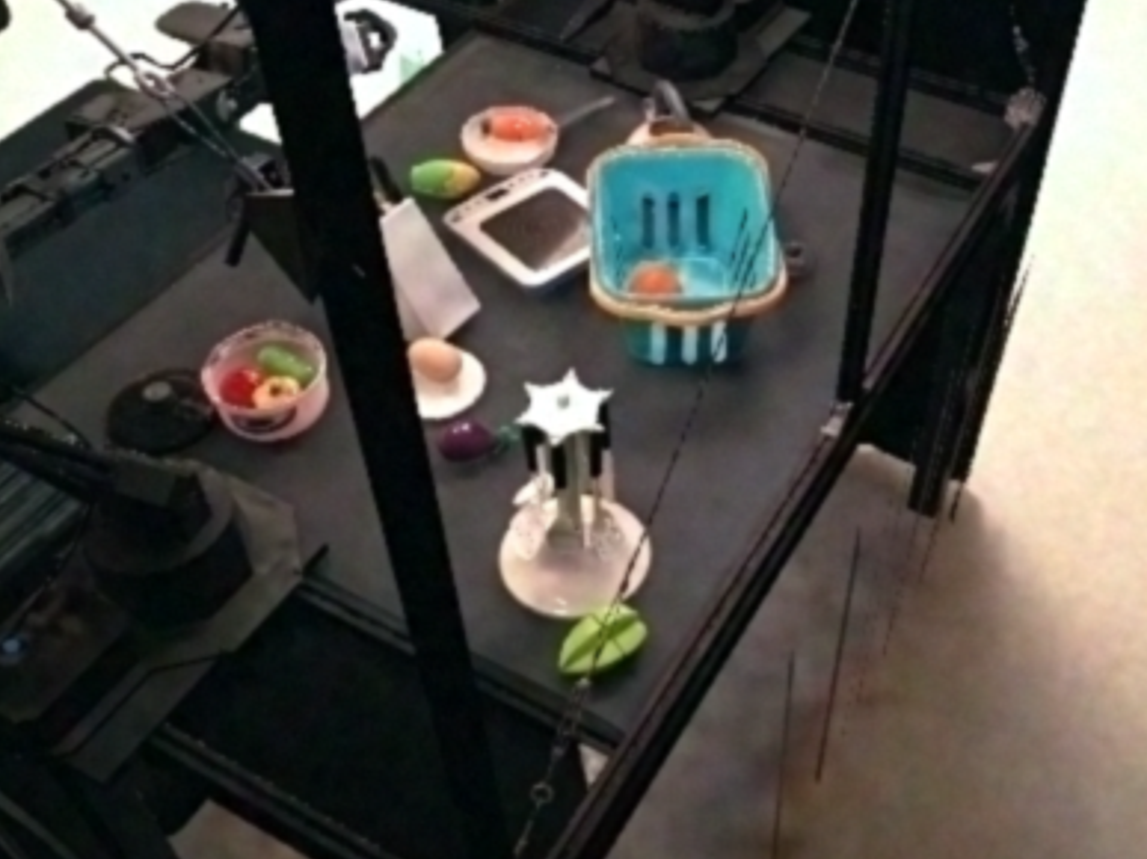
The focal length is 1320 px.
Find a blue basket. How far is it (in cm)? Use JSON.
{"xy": [712, 297], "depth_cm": 127.0}
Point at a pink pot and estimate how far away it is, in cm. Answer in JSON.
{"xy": [253, 422], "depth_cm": 126.2}
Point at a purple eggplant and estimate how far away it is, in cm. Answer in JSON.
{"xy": [457, 436], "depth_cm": 126.2}
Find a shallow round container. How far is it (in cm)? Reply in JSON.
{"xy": [529, 158], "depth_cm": 162.3}
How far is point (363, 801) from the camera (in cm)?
105.3
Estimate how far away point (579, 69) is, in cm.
176.3
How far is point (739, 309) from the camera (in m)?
1.267
